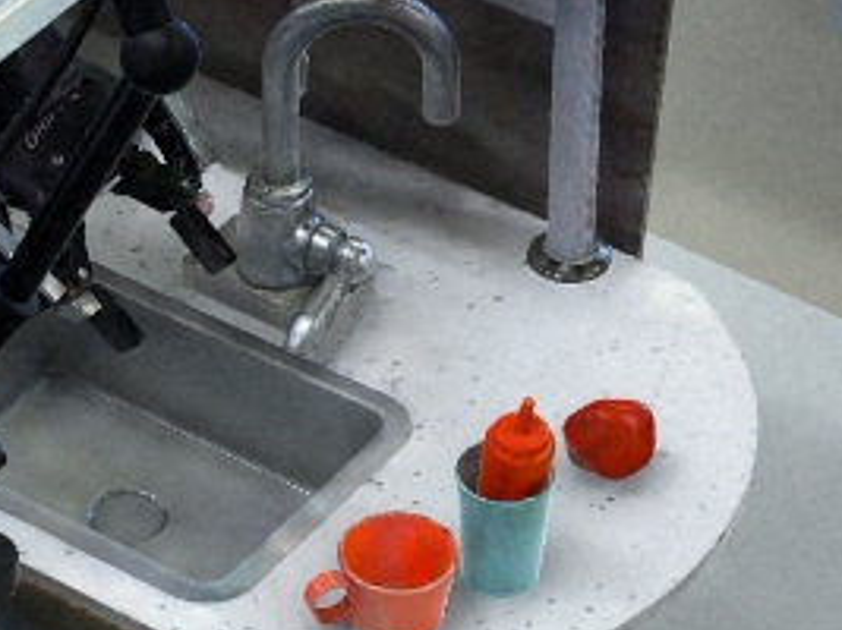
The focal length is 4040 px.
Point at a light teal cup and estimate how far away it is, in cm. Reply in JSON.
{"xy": [484, 552], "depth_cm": 194.4}
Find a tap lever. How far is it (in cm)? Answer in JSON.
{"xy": [307, 329], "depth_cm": 207.6}
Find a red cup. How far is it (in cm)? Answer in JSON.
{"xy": [383, 571], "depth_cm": 196.7}
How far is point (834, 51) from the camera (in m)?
3.272
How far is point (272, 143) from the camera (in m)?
2.074
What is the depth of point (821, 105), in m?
3.216
